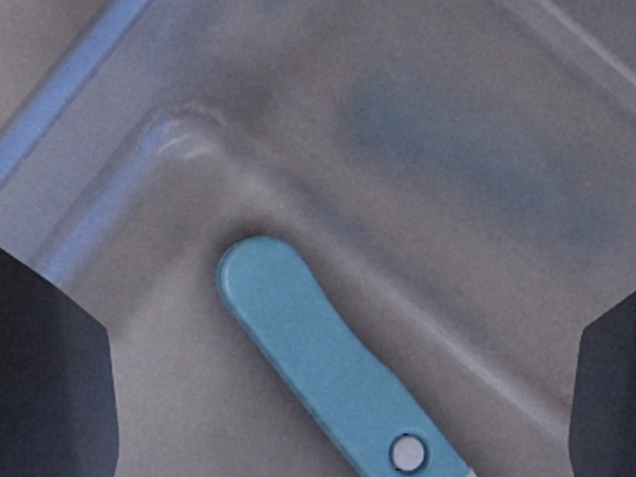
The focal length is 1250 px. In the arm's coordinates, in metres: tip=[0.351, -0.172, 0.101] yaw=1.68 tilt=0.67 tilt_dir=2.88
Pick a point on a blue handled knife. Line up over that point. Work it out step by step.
Blue handled knife: at (295, 320)
Spot straight below the gripper: (157, 374)
Offset right in the picture ≈ 0.020 m
Offset up in the picture ≈ 0.009 m
Picture right, in the arm's axes = (cos(yaw), sin(yaw)) = (cos(1.68), sin(1.68)) = (-0.109, 0.994)
Picture up, in the arm's axes = (-sin(yaw), cos(yaw)) = (-0.994, -0.109)
Move = offset right × picture right + offset up × picture up = 0.020 × (-0.109, 0.994) + 0.009 × (-0.994, -0.109) = (-0.011, 0.019) m
New position = tip + move = (0.351, -0.172) + (-0.011, 0.019) = (0.340, -0.153) m
Distance to move = √((-0.011)² + 0.019²) = 0.022 m
Lined up before moving (within 0.02 m)? 0.022 ≥ 0.02, so no
